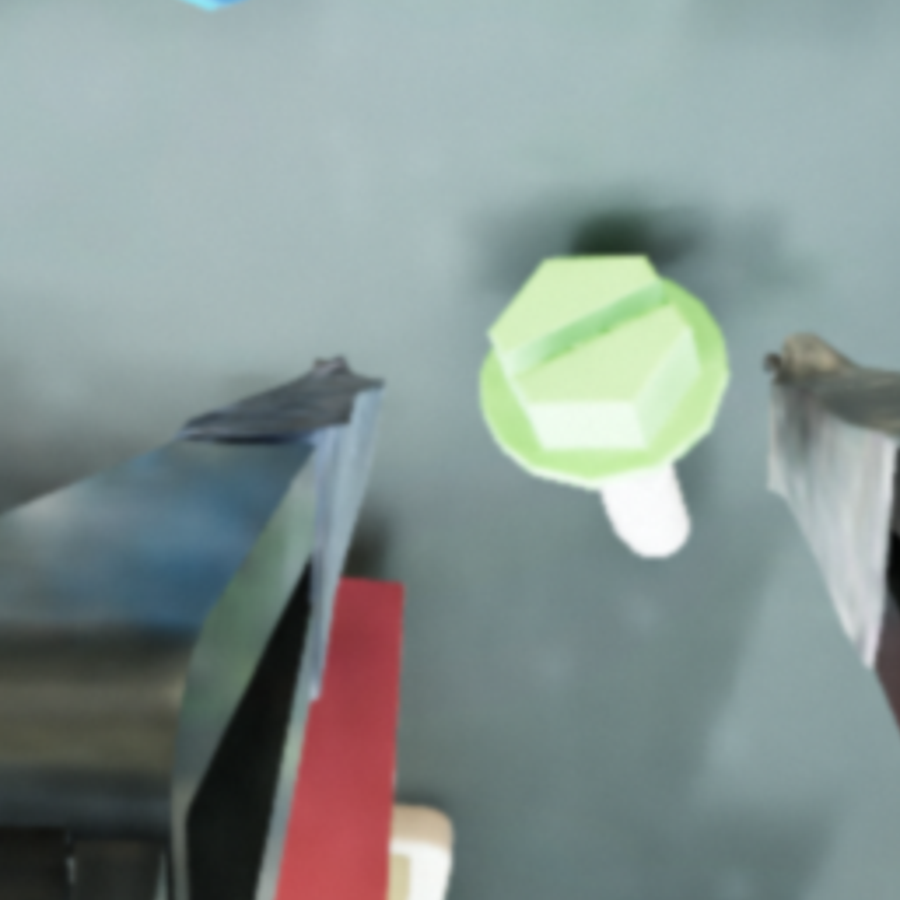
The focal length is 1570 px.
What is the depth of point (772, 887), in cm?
33.0
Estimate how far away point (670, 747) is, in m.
0.301
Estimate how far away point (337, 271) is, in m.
0.232
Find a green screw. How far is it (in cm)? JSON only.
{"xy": [565, 355], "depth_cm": 20.9}
